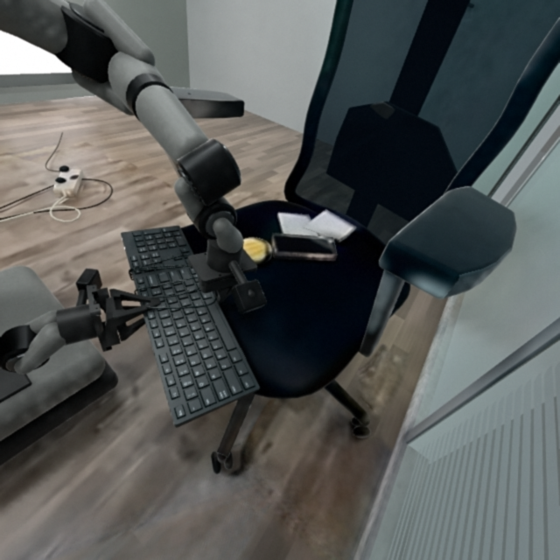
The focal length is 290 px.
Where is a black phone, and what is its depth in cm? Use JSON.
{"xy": [313, 246], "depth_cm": 71.5}
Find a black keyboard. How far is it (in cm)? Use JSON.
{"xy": [220, 380], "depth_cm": 43.2}
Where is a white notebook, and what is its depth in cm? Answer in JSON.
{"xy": [304, 221], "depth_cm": 80.5}
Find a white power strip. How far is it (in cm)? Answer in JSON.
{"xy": [66, 182], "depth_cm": 148.5}
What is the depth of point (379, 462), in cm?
82.7
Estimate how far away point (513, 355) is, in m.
0.540
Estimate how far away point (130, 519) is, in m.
0.657
